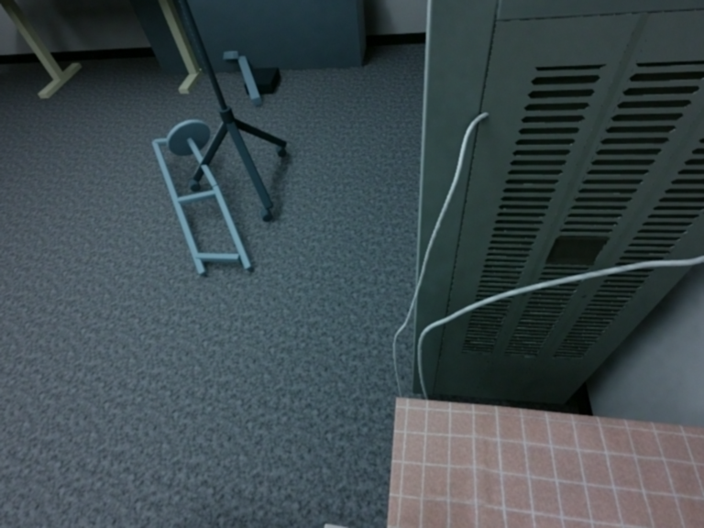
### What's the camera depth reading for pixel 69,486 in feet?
4.5 feet or so.

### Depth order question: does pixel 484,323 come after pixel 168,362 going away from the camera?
no

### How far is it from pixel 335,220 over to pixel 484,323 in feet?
Somewhere around 3.9 feet.

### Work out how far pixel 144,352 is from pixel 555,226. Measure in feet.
Best guess: 5.3 feet.

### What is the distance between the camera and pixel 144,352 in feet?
Depth: 5.4 feet.

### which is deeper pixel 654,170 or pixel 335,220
The farther one is pixel 335,220.

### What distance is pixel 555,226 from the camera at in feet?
Roughly 2.2 feet.

